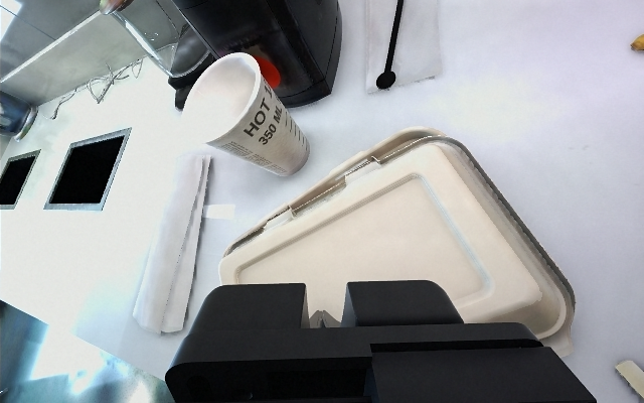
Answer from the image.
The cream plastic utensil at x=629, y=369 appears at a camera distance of 15 centimetres.
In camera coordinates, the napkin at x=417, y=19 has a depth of 29 centimetres.
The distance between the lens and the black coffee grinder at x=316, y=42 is 27 centimetres.
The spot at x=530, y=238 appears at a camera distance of 15 centimetres.
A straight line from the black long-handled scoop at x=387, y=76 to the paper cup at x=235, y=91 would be 17 centimetres long.
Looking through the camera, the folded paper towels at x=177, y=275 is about 33 centimetres away.
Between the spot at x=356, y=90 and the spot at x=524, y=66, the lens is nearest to the spot at x=524, y=66.
